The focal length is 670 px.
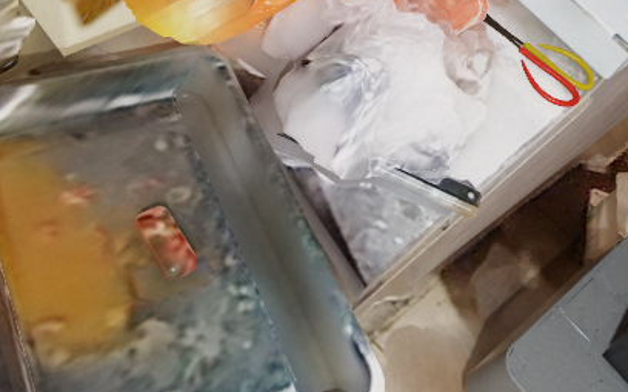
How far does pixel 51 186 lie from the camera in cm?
63.9

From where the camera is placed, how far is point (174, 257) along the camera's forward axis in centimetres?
60.8

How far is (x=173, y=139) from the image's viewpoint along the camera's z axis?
69.4cm

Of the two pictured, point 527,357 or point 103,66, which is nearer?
point 103,66

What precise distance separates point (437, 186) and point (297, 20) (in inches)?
8.86

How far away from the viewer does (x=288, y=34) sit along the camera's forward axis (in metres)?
0.71

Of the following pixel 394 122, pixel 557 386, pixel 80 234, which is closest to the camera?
pixel 80 234

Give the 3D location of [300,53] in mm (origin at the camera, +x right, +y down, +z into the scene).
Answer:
(-14, -152, 709)

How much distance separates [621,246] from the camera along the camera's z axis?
1450 mm

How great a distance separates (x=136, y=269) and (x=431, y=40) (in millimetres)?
375

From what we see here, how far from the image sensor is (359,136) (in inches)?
26.43

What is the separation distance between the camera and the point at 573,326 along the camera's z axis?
1331 millimetres

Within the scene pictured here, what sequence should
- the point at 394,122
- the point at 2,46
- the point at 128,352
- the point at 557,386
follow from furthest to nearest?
the point at 557,386 > the point at 2,46 > the point at 394,122 > the point at 128,352

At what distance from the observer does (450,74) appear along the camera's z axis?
2.455 ft

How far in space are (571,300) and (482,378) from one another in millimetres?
238

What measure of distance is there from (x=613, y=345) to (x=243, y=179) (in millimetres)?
955

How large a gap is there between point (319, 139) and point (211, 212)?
0.13 metres

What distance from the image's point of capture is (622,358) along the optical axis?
1.27 m

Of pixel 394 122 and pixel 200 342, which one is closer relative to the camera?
pixel 200 342

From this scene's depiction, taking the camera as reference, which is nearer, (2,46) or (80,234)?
(80,234)

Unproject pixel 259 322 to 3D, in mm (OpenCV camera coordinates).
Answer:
(-50, 114, 620)

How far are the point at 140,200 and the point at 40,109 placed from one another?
0.431 ft

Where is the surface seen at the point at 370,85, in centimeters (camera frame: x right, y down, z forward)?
(5.5, -11.0, 65.9)
